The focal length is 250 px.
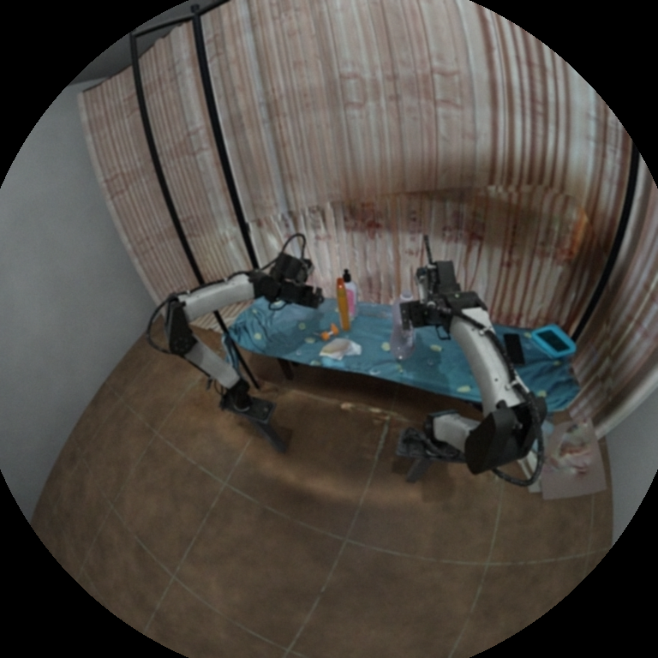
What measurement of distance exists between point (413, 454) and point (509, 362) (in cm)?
44.1

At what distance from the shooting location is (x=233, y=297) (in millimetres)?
560

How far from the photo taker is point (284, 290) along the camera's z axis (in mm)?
651

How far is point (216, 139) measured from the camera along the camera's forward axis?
630mm

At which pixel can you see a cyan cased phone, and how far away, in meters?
[545,334], 0.739 meters

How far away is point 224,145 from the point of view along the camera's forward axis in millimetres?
661

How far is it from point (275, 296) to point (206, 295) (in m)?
0.197

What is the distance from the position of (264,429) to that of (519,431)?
849 millimetres

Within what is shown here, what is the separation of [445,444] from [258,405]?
58.4cm

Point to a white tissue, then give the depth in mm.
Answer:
[337,344], 942 mm

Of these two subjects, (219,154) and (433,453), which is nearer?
(433,453)

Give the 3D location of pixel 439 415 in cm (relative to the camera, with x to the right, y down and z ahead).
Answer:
(25.8, 20.0, 51.0)

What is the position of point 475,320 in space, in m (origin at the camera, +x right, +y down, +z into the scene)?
(0.233, -0.014, 0.344)

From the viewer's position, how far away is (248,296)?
0.581m

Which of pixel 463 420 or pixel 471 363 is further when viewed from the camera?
pixel 463 420

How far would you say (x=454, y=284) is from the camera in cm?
43.6

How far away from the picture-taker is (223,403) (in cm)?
77.9

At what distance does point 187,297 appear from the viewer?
494 millimetres

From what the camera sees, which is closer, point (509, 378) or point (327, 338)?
point (509, 378)

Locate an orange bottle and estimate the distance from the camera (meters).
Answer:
[339, 287], 0.871 meters
